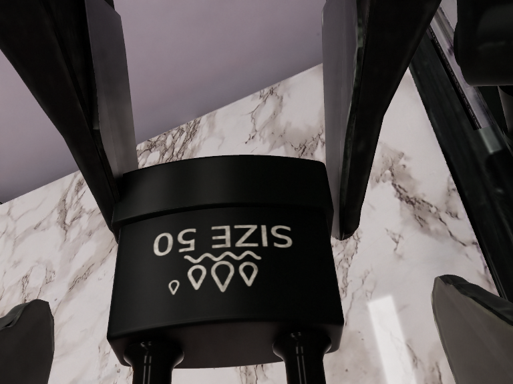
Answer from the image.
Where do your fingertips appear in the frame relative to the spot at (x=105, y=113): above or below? The fingertips appear below the spot at (x=105, y=113) in the frame.
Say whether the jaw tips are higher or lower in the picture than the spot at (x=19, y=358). In the picture, the jaw tips appear higher than the spot at (x=19, y=358).
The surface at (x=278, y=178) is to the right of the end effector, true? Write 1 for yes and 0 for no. 1
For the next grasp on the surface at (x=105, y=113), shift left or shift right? Relative to the gripper, the surface at (x=105, y=113) is on the left.
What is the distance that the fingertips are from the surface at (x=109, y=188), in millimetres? From the fingertips, the distance to the surface at (x=109, y=188) comes to 41 millimeters.
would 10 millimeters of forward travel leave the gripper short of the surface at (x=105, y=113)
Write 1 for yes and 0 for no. 1
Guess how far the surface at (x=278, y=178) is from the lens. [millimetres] The surface at (x=278, y=178) is at a depth of 140 millimeters.
